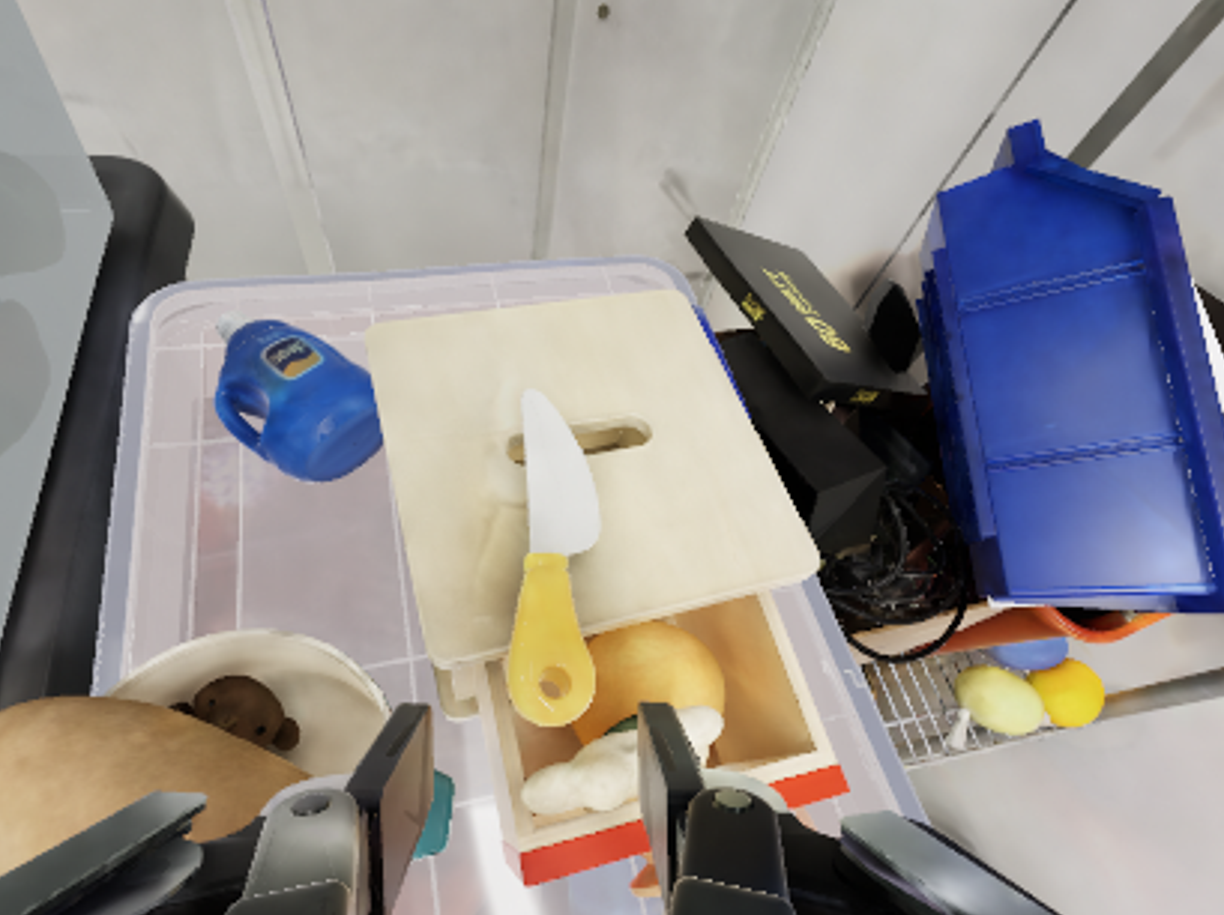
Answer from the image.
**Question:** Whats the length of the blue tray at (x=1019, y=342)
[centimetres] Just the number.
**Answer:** 36.9

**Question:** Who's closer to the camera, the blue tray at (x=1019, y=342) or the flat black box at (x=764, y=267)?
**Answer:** blue tray

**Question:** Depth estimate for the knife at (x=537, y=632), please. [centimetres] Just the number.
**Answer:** 18.4

